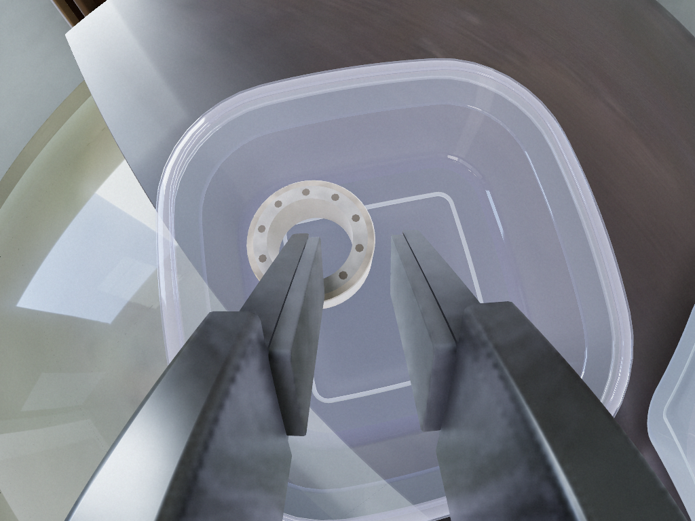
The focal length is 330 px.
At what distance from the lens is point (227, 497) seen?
0.85 inches

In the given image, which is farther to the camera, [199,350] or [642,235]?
[642,235]

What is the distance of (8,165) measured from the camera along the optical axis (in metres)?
0.904

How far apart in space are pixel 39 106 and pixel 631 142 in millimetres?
1809

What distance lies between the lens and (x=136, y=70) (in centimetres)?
15.3

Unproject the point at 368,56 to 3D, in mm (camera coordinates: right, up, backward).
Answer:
(11, 104, -147)

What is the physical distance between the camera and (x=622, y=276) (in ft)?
0.382

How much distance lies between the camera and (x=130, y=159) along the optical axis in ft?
0.446

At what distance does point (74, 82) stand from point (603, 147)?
5.786 ft

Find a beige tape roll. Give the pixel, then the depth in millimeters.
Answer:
[327,195], 105 millimeters

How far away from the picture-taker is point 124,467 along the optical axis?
16mm

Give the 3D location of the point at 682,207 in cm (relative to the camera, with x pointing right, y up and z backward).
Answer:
(20.4, 3.2, -12.5)

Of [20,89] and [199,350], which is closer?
[199,350]

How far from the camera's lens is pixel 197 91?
14.5 centimetres

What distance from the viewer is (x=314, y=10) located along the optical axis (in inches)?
6.25

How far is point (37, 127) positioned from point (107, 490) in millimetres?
1790

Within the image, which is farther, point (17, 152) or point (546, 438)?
point (17, 152)

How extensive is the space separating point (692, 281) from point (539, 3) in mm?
219
